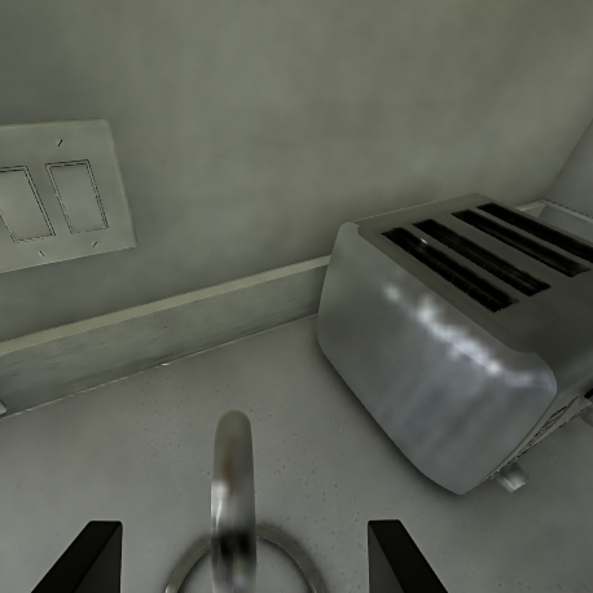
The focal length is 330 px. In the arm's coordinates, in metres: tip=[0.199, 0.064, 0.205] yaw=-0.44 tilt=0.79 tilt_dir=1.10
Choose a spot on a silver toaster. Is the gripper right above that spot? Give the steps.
Silver toaster: pixel (452, 325)
Spot straight below the gripper: below the image
Error right in the image ≈ 0.164 m
Error up in the image ≈ 0.169 m
Image right, in the arm's axes = (cos(yaw), sin(yaw)) = (cos(-0.44), sin(-0.44)) = (0.905, -0.426)
Image up, in the arm's axes = (-sin(yaw), cos(yaw)) = (0.426, 0.905)
Move = error right · image right + error up · image up = 0.164 · (0.905, -0.426) + 0.169 · (0.426, 0.905) = (0.220, 0.083) m
Goal = tip + move = (0.199, 0.064) + (0.220, 0.083) = (0.419, 0.147) m
Distance to move = √(0.220² + 0.083²) = 0.235 m
Lined up (within 0.02 m)? 0.235 ≥ 0.02, so no
